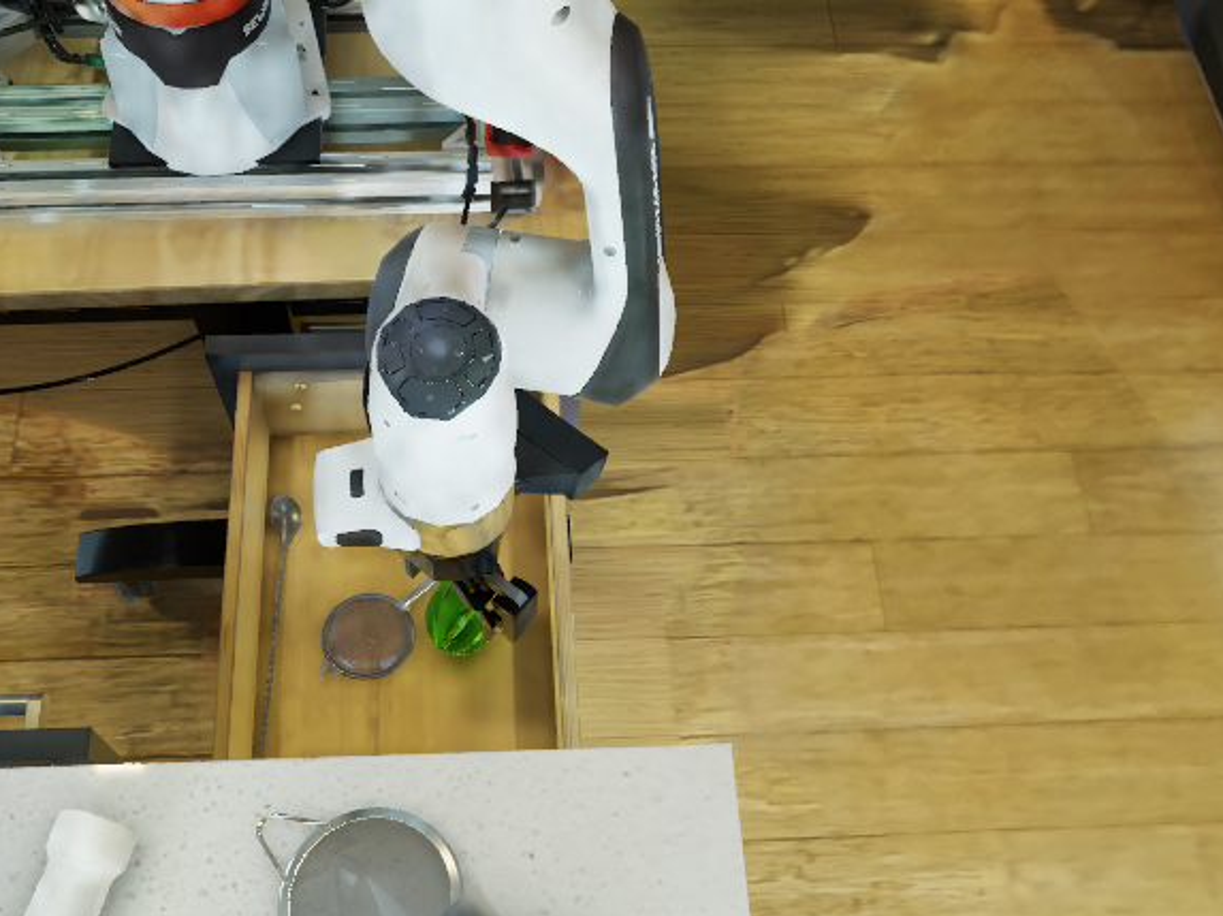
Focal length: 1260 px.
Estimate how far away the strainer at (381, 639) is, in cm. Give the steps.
Real size ~ 7.0 cm
Edges: (369, 593), (390, 674)
Apparent size = sqrt((390 - 369)**2 + (674 - 593)**2) = 84 px
Depth = focal length * real size / apparent size = 1260 * 7.0 / 84 = 105.0 cm
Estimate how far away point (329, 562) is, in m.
1.073
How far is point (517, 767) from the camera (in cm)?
68.8
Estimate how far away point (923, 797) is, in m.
1.619
